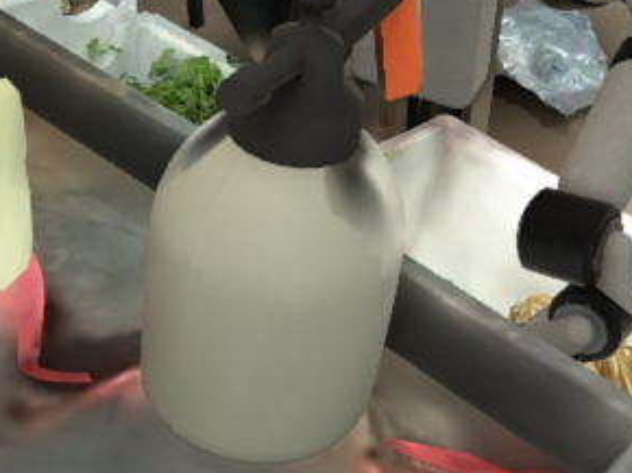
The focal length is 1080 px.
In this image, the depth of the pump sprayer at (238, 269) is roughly 49.5 cm.
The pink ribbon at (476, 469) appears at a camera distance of 58.4 cm.
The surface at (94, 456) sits 57.1 cm from the camera.
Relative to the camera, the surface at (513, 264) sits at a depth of 116.2 cm.
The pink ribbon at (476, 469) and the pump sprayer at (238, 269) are 18.6 cm apart.
